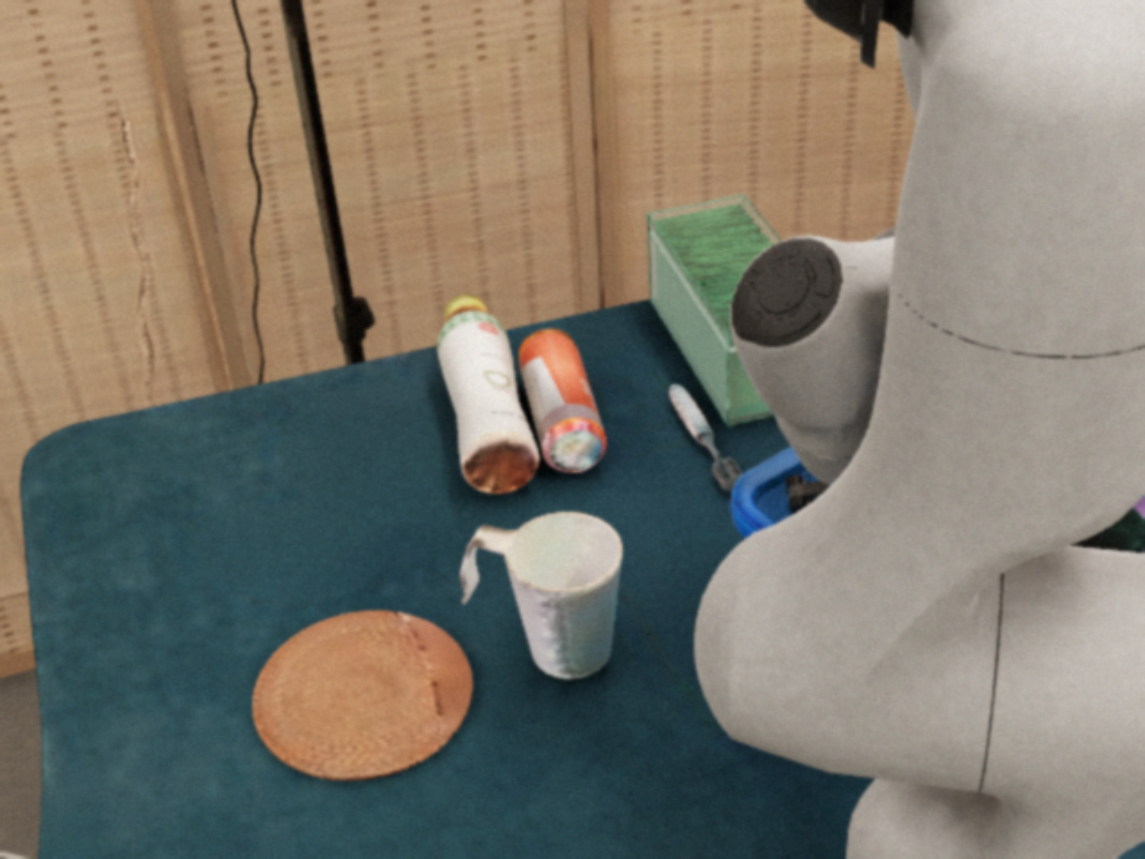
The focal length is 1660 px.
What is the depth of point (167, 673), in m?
1.212
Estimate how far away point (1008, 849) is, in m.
0.727
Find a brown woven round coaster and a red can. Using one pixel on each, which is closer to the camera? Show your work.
Brown woven round coaster: pixel (407, 700), depth: about 117.2 cm
Red can: pixel (559, 385), depth: about 137.3 cm
Comparison: 117.2 < 137.3
Closer: brown woven round coaster
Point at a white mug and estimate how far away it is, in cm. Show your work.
Position in the image: (559, 559)
Edges: (531, 649), (546, 515)
Size in the image = sqrt((546 - 531)^2 + (649 - 515)^2) = 135 px
Physical size: about 9.6 cm
Depth = focal length * physical size / size in the image = 1660 * 9.6 / 135 = 118.0 cm
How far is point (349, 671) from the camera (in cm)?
119.7
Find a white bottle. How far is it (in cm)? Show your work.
Position in the image: (483, 459)
Edges: (453, 405), (516, 392)
Size in the image = sqrt((516 - 453)^2 + (405 - 392)^2) = 64 px
Physical size: about 5.4 cm
Depth = focal length * physical size / size in the image = 1660 * 5.4 / 64 = 140.1 cm
